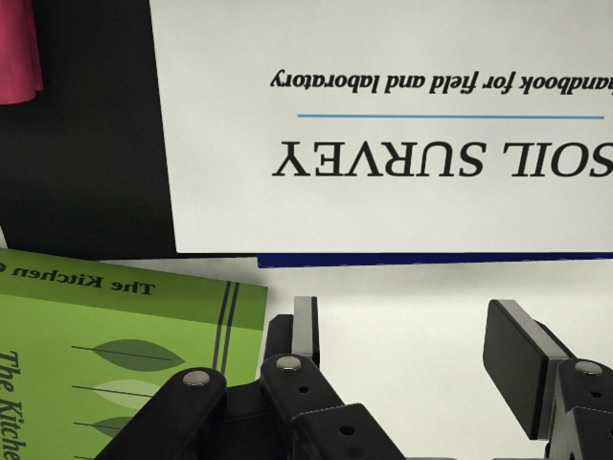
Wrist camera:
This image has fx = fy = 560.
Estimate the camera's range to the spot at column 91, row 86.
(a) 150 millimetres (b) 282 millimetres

b

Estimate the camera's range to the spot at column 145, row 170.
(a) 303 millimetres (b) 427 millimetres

a

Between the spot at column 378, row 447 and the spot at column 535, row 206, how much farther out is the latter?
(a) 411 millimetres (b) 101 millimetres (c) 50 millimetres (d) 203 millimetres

b

